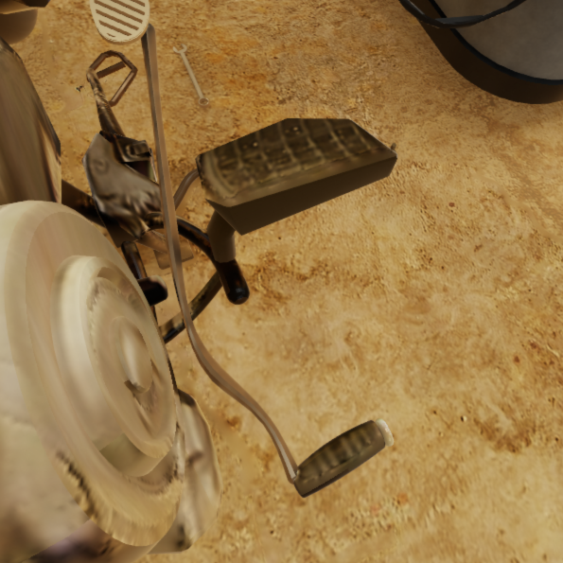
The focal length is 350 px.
1. Q: distance between pixel (8, 545) and the motorcycle pedal @ (118, 21), in cm?
20.6
2. Estimate the distance between the camera and pixel (295, 159). I need it in cm.
17.1
3. i need the depth for the motorcycle pedal @ (118, 21)
I need it in cm.
17.6
